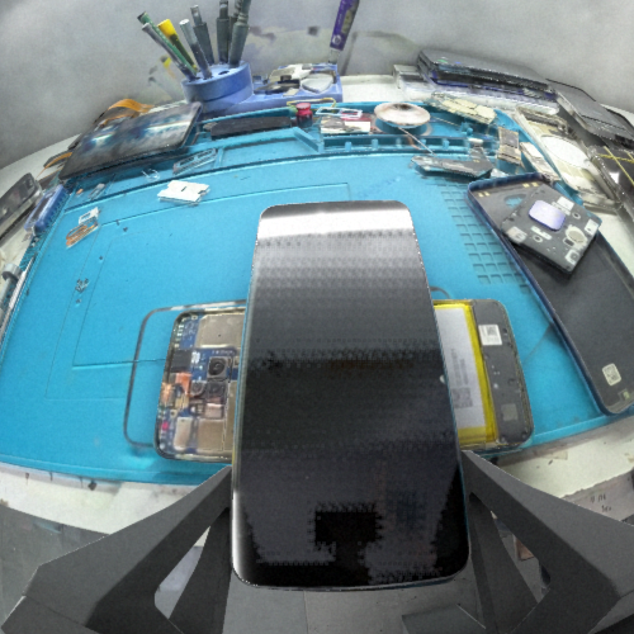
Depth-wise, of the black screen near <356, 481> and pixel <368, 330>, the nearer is the black screen near <356, 481>.
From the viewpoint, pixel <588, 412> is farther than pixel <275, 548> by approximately 41 mm.
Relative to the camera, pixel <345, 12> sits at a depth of 236 mm.
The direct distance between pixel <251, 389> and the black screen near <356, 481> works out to 48 mm.
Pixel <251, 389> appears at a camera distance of 118 mm.
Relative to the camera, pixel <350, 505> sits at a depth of 94 mm.
